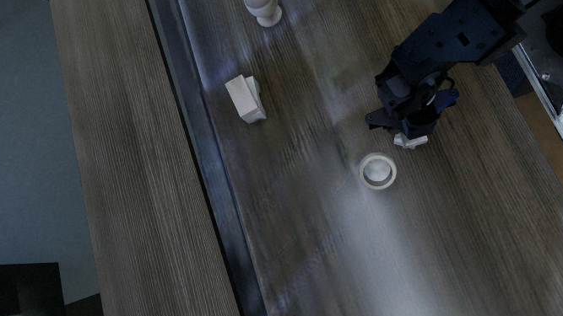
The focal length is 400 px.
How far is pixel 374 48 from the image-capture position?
0.590 metres

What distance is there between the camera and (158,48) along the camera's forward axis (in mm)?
527

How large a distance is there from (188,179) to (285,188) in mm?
155

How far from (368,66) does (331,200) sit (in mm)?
204

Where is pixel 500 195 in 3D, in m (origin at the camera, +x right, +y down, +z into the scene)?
(0.275, 0.047, 0.507)

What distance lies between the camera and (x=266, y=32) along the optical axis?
2.103 feet

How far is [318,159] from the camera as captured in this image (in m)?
0.575

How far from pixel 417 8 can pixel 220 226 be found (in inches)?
16.87

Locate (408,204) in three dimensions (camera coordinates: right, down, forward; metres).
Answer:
(0.168, 0.061, 0.532)

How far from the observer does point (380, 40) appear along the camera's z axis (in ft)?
1.939

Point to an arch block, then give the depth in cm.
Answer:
[252, 86], 59.3 cm

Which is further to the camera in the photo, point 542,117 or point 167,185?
point 542,117

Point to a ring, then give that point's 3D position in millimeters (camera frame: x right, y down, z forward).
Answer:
(387,159), at (119, 2, 450)

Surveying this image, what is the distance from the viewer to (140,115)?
511mm

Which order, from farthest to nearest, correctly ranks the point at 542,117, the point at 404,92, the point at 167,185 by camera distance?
the point at 542,117
the point at 167,185
the point at 404,92

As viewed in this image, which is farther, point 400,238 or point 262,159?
point 262,159

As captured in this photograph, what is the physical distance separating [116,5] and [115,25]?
1.24 inches

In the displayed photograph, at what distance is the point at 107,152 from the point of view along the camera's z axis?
511 mm

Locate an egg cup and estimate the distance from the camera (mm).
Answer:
(272, 17), 632 mm

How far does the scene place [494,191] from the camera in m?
0.510
